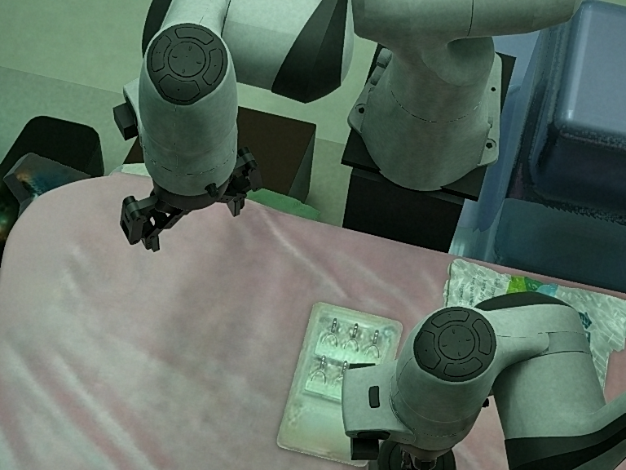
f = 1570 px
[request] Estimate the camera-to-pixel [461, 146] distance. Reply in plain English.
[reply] Pixel [461, 146] sits about 1.83 meters away.
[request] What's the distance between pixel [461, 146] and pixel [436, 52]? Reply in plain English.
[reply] It's about 0.22 meters.
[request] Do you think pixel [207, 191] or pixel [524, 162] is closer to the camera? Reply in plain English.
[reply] Pixel [207, 191] is in front.
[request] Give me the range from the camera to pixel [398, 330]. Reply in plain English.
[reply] Around 1.81 meters.
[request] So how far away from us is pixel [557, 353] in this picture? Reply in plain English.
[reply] Roughly 1.40 meters.
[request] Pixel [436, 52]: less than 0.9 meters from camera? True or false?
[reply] false
